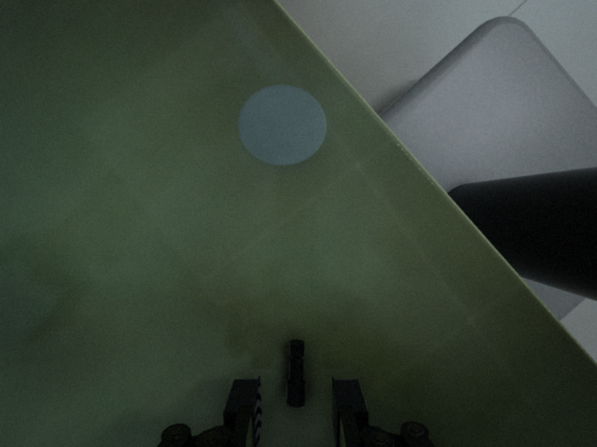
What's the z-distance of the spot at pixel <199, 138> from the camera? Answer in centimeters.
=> 14.3 cm.
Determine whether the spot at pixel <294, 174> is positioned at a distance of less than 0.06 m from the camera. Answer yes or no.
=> No.
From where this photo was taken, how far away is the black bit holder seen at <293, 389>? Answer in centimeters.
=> 14.1 cm.
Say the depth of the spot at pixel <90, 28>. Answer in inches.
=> 5.5 in.
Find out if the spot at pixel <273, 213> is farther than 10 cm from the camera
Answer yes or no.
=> Yes.
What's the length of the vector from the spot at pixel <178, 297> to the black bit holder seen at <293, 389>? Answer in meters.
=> 0.056 m.
